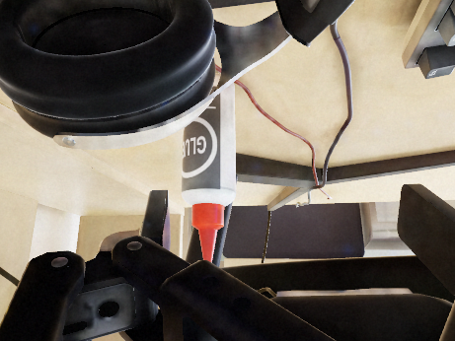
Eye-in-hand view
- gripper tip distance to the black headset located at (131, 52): 82 millimetres
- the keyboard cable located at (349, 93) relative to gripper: right: 100 millimetres, up: 6 millimetres, forward: 192 millimetres
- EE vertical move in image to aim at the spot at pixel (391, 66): up
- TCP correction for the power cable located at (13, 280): left: 231 millimetres, down: 213 millimetres
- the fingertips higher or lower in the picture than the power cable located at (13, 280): higher
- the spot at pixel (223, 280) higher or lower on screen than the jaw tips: lower
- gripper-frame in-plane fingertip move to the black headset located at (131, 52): left: 58 millimetres, up: 57 millimetres
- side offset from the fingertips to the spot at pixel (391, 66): right: 120 millimetres
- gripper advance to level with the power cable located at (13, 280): 248 millimetres
